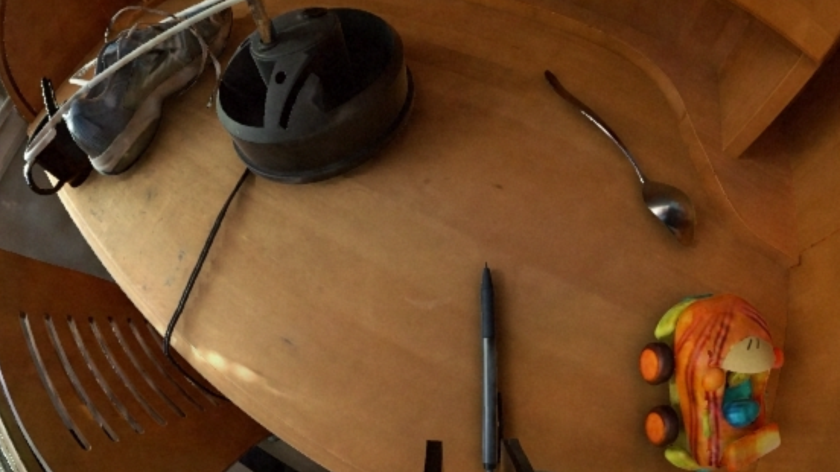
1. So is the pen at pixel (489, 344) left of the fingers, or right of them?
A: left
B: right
B: right
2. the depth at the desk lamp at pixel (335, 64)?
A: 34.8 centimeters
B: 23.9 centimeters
B: 23.9 centimeters
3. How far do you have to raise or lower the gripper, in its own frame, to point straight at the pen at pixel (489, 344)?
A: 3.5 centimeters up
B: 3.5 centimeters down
A: 3.5 centimeters up
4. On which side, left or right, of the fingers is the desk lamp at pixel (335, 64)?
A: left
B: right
A: left
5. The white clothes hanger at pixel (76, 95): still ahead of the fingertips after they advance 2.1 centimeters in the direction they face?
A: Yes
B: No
A: Yes
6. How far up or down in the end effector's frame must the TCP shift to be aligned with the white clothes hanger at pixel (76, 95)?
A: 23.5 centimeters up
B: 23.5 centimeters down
A: 23.5 centimeters up
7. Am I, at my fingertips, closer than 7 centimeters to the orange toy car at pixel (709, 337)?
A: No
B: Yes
A: No
